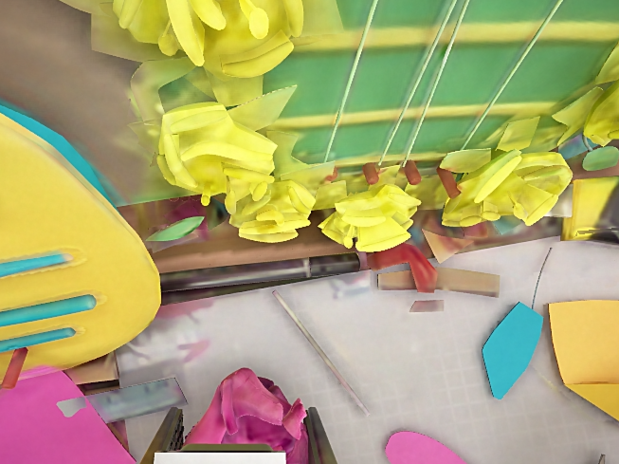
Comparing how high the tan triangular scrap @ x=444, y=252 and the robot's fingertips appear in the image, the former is higher.
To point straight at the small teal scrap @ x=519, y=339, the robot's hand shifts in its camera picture up.
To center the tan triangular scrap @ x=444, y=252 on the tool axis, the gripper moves 119 millimetres right and 85 millimetres up.
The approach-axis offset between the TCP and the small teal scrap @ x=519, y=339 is 32 millimetres.
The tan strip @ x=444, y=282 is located 143 millimetres from the end effector's fingertips.
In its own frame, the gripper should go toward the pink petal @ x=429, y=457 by 107 millimetres right and 33 millimetres down.
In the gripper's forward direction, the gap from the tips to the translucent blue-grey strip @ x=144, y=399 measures 46 millimetres.
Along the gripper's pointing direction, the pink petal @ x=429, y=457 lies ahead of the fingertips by 27 millimetres.
